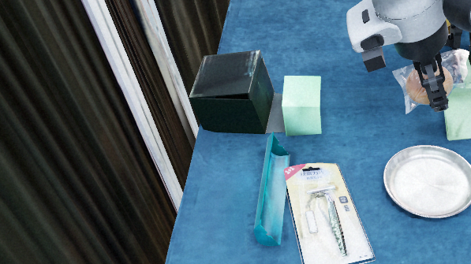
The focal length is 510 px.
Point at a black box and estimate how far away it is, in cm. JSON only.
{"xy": [232, 85], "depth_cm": 82.7}
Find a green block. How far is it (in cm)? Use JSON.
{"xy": [303, 115], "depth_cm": 83.1}
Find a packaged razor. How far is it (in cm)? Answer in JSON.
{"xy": [315, 217], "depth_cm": 74.6}
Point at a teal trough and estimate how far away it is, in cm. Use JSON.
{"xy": [276, 181], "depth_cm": 81.0}
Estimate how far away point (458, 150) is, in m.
0.825
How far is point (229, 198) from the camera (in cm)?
80.0
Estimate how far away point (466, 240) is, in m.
0.722
